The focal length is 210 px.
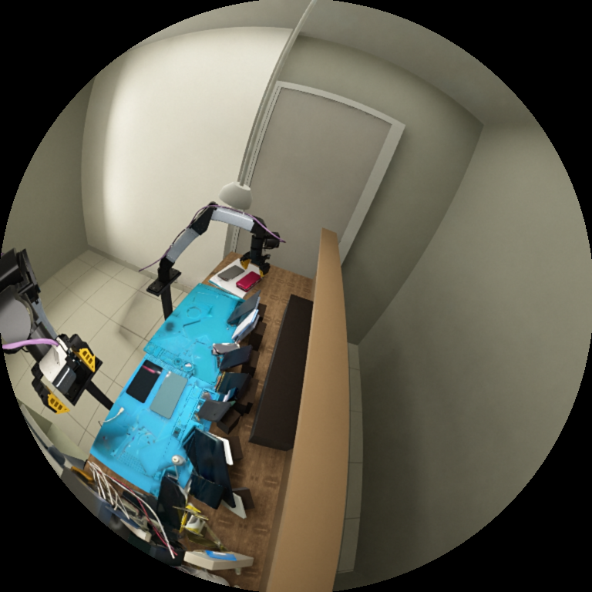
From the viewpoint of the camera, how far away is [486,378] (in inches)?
24.32

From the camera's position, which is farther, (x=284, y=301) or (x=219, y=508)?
(x=284, y=301)

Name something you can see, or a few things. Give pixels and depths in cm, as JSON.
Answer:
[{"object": "upright black phone", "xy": [216, 472], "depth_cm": 34.0}, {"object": "blue silicone mat", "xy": [200, 304], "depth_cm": 85.9}, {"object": "black screen", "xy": [146, 378], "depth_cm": 51.9}]

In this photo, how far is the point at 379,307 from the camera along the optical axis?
190.1 centimetres

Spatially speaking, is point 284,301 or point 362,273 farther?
point 362,273

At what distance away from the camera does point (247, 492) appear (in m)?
0.319

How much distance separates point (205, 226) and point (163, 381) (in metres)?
0.603

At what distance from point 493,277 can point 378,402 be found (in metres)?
1.256

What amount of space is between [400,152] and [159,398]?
1.895 metres

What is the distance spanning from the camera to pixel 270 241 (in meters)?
0.897

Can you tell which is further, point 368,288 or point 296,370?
point 368,288

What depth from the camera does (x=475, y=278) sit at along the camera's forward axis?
34.51 inches

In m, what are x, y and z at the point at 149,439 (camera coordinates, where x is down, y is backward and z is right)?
(0.417, -0.383, -0.426)

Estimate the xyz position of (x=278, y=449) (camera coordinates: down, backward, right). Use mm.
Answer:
(463, -501, -53)

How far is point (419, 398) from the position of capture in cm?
102.5

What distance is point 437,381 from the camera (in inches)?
37.06

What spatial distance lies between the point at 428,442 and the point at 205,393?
116.9 cm

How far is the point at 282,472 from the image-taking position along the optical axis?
453mm
